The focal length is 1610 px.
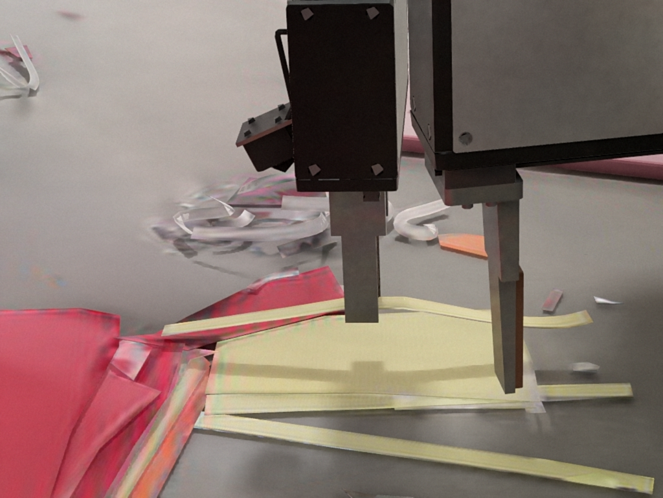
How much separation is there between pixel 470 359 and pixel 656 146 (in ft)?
0.924

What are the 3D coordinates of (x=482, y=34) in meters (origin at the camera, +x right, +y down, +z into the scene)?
(0.047, -0.067, 0.498)

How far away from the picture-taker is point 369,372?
0.781 m

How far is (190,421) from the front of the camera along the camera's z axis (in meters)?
0.749

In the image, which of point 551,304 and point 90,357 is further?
point 551,304

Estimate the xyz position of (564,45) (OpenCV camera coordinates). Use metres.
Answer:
(0.073, -0.064, 0.504)

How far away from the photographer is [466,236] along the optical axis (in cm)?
91.9

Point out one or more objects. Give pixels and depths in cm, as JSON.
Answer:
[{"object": "curled white strip", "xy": [427, 209], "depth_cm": 94.6}, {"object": "long yellow paper strip", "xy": [339, 306], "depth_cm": 78.5}]

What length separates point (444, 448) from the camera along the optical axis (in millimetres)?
719

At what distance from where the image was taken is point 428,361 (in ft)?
2.585

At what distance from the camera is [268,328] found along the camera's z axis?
822mm

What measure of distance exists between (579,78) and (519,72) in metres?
0.020

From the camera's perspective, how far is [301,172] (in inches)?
26.83

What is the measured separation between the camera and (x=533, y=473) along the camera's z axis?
0.698 metres

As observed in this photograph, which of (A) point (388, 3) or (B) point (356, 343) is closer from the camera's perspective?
(A) point (388, 3)

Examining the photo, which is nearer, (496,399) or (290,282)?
(496,399)

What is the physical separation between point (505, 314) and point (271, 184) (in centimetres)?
42.0

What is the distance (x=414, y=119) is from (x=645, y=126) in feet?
0.256
